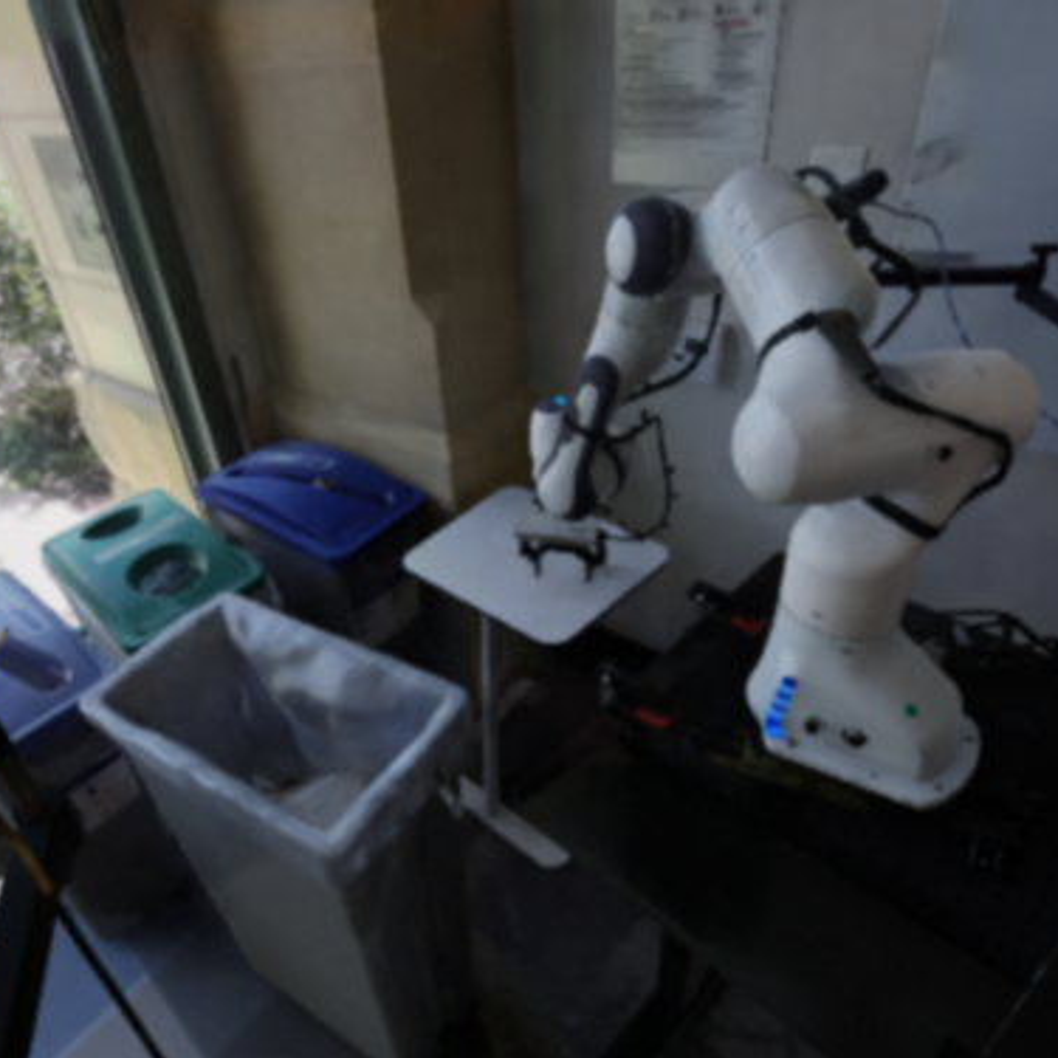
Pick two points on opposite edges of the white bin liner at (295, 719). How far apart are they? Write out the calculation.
Physical span ≈ 29.4 cm
Endpoints: (229, 820), (349, 640)
Span in the image = √((349 − 229)² + (820 − 640)²) = 216 px
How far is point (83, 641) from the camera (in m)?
1.42
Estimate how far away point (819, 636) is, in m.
0.75
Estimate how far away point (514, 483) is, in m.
1.86
